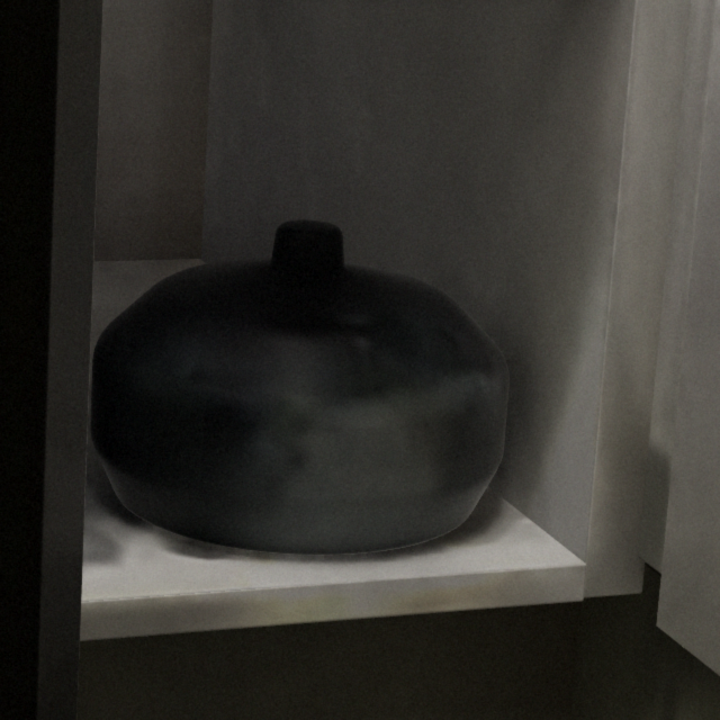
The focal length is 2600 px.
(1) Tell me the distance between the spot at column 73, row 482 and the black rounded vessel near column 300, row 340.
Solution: approximately 0.41m
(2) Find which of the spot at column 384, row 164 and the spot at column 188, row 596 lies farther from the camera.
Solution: the spot at column 384, row 164
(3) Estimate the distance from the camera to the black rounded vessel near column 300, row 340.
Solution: approximately 1.19m
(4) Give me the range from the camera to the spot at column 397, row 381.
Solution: approximately 1.19m
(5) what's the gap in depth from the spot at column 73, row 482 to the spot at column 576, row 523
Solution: approximately 0.45m
